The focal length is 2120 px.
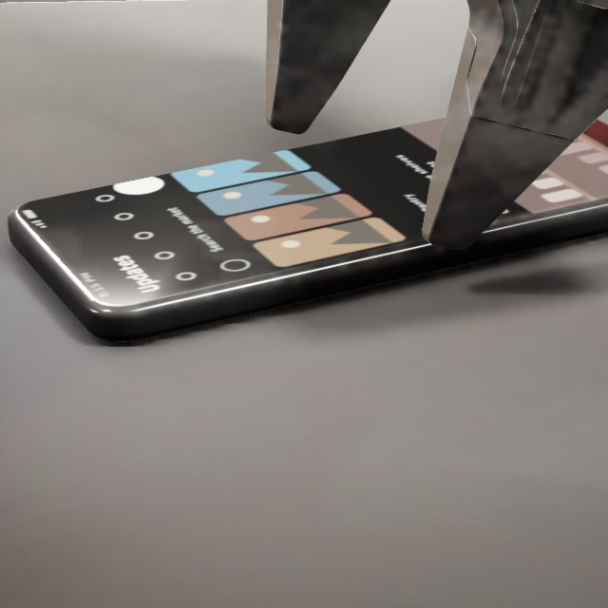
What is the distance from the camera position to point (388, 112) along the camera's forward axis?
1.968 feet

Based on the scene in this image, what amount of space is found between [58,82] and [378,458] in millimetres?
256

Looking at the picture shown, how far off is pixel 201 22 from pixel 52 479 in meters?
0.299

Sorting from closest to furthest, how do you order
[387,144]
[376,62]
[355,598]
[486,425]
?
1. [355,598]
2. [486,425]
3. [387,144]
4. [376,62]

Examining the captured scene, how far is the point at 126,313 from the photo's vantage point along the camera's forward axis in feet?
1.525

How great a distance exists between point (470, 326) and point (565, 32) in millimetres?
68

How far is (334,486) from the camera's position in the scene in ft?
1.337

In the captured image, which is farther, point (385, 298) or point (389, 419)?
point (385, 298)

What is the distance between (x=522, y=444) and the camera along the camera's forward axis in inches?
16.53

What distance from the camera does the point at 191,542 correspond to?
1.283 ft

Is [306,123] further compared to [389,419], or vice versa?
[306,123]

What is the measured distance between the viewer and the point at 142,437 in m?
0.429

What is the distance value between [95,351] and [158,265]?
1.15 inches

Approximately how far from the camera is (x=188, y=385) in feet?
1.476

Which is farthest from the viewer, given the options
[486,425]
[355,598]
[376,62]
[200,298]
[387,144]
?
[376,62]

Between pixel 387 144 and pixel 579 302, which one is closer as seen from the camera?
pixel 579 302

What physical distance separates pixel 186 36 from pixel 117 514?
0.980 ft

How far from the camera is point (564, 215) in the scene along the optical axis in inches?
19.86

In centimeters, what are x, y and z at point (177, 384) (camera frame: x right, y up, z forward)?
(-2.7, -1.7, 45.0)

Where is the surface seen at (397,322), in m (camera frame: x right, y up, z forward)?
(0.021, -0.004, 0.474)

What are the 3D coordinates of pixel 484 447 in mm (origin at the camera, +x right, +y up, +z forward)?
(36, -28, 419)

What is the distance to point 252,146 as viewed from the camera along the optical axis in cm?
58.0

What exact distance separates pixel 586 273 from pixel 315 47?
10.5 cm
